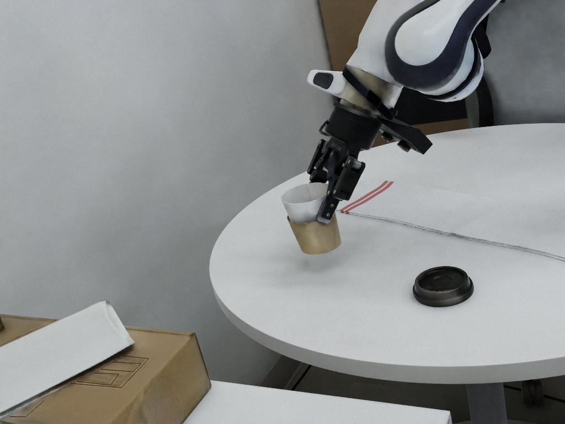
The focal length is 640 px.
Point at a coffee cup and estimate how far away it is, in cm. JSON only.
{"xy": [321, 242], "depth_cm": 94.6}
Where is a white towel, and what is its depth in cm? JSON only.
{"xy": [497, 226], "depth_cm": 99.3}
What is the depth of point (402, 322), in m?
0.82
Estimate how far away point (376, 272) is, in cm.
95.9
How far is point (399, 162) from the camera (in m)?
1.40
